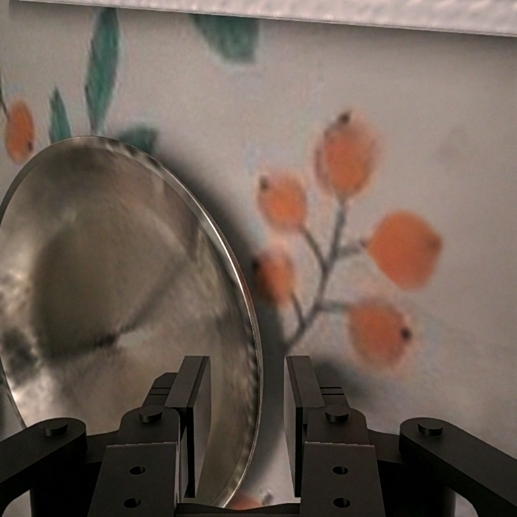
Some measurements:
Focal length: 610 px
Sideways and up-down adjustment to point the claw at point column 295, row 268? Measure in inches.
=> right 0.6 / up 1.3
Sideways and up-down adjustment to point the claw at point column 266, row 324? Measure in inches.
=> right 0.2 / up 0.5
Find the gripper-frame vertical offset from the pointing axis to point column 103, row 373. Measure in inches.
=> down 0.7
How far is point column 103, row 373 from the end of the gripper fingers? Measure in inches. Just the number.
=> 3.5
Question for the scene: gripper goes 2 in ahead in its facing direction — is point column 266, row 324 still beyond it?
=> no
